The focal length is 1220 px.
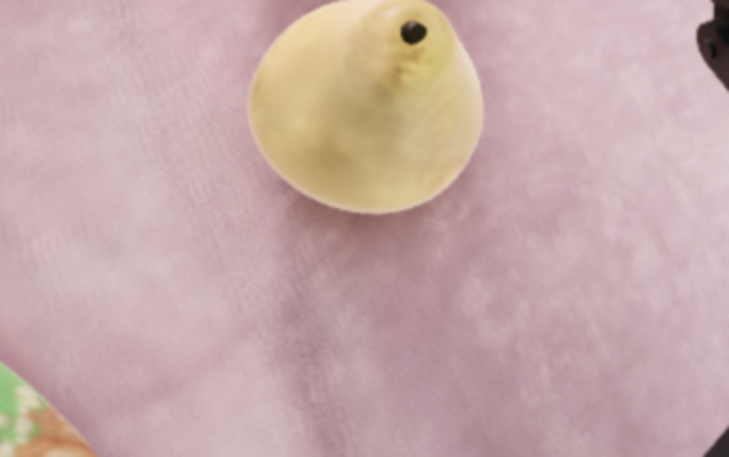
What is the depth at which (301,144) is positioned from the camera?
377mm

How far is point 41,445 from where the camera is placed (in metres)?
0.367

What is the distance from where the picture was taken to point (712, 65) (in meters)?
0.278

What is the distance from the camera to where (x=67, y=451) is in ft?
1.215

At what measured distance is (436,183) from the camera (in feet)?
1.278

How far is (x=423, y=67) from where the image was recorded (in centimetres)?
35.2
